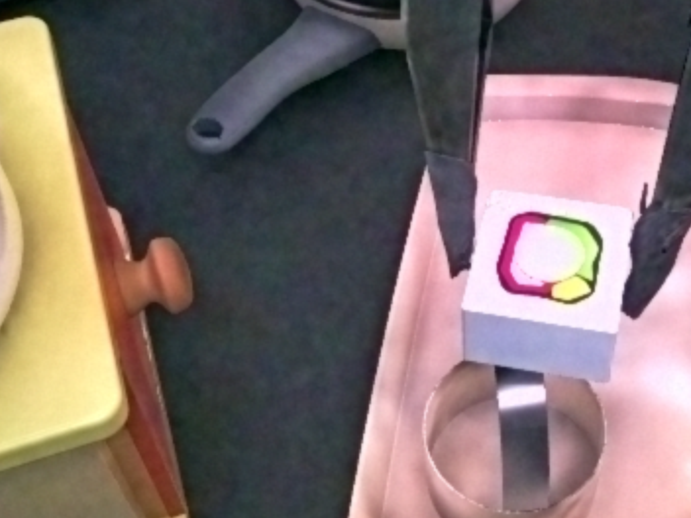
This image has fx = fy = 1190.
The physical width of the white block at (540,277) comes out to 0.04 m.
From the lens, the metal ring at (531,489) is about 0.34 m away.
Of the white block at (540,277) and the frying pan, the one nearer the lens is the white block.
